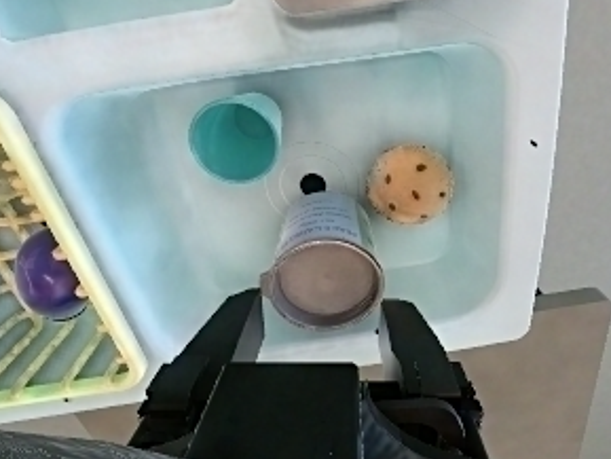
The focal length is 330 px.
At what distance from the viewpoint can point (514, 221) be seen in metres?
0.163

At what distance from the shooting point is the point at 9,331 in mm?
280

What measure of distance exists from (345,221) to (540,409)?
421mm

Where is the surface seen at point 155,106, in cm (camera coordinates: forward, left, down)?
(20.2, 8.8, -7.6)

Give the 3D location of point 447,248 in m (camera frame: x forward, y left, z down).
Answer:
(0.242, -0.111, 0.013)

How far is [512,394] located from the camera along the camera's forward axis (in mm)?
403

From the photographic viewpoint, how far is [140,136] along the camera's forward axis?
20.5 centimetres

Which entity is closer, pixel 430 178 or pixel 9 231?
pixel 430 178

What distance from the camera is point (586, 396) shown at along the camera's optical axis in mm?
401

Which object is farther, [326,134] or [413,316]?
[326,134]

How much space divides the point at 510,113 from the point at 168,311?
0.747 feet

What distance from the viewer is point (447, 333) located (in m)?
0.209

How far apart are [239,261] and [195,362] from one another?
0.491 ft

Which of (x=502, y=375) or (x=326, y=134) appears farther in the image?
(x=502, y=375)

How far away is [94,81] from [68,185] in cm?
5.4

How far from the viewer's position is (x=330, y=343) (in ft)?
0.718

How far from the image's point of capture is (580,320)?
1.103 ft
